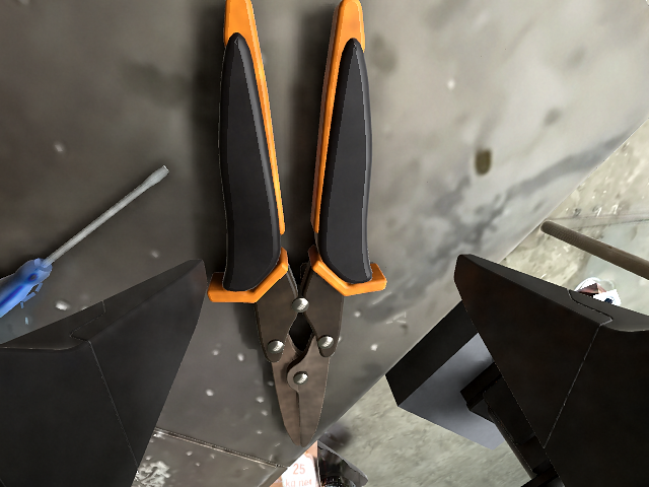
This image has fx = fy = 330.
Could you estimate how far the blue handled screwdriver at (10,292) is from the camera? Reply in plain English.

Roughly 16.7 centimeters.

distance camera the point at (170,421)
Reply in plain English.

It's roughly 24.2 centimeters from the lens.

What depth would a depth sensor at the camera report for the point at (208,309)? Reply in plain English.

20.5 centimeters or so.

